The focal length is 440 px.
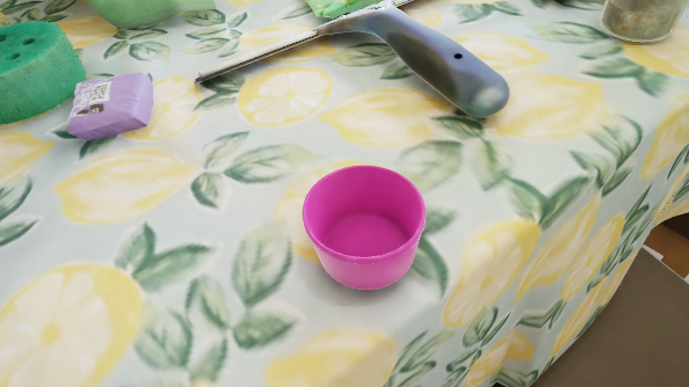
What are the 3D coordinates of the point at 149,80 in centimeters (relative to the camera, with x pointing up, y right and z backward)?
(9.3, -16.1, -36.1)

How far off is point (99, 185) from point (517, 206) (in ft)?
0.85

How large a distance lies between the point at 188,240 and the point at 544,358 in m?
0.36

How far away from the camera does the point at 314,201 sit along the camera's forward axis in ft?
0.72

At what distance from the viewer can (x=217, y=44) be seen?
1.300 feet

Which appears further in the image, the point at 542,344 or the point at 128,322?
the point at 542,344

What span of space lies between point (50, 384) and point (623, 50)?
420 mm

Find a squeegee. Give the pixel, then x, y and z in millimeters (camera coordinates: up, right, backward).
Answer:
(469, 93), at (64, 79, -280)

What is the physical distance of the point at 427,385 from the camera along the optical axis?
29.9 cm

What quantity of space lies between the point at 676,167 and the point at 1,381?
0.48m

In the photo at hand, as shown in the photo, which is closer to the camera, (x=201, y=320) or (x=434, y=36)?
(x=201, y=320)

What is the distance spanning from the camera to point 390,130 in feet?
0.97

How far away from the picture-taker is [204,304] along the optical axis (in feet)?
0.72

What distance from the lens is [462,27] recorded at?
0.38 metres

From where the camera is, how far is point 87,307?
0.22 metres

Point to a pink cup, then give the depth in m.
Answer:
(369,216), 0.244 m

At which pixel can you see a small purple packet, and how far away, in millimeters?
(135,102), 325 millimeters

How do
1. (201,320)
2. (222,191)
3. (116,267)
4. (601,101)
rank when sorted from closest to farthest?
1. (201,320)
2. (116,267)
3. (222,191)
4. (601,101)

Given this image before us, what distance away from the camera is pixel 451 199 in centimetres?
25.2

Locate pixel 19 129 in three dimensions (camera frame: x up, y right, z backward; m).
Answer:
(0.049, -0.250, -0.334)
